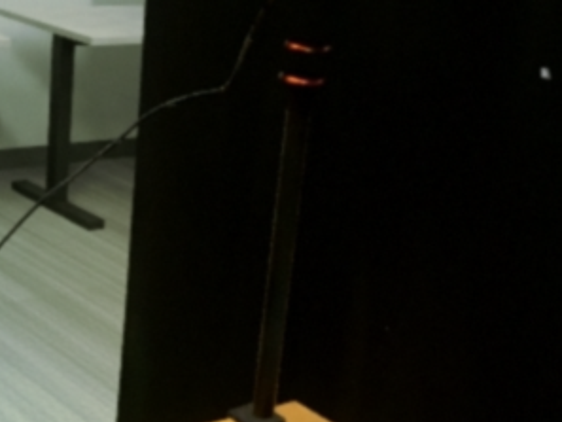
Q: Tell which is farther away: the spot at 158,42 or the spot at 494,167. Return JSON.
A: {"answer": "spot at 158,42"}
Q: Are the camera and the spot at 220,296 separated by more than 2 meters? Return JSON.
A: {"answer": false}
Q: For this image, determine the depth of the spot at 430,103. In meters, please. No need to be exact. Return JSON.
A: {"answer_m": 1.2}
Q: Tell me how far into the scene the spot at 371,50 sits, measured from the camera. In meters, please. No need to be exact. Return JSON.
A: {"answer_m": 1.2}
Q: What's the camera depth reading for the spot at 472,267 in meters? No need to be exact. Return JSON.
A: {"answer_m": 1.2}
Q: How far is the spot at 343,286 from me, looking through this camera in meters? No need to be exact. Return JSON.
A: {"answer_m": 1.3}
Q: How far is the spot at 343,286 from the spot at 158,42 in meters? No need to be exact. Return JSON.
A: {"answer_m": 0.4}
